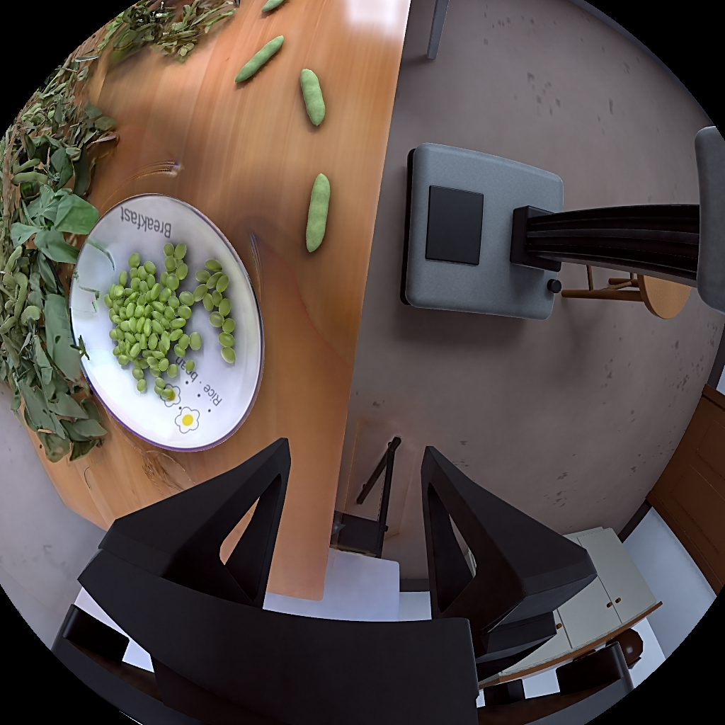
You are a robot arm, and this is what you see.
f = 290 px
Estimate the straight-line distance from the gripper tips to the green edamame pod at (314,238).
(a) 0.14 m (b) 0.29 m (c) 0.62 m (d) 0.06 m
(a)
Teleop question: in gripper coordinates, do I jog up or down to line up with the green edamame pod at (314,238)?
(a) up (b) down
(a)
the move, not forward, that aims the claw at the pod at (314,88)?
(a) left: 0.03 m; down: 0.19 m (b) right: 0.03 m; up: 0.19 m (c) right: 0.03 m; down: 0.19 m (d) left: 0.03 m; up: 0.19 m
(d)
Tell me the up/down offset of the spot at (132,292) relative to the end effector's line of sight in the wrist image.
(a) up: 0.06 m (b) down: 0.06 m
(a)
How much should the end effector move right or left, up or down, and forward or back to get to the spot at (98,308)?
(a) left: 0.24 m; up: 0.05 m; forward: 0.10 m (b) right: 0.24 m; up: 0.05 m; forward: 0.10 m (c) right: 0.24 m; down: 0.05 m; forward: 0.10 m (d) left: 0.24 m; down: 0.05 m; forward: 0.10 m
(a)
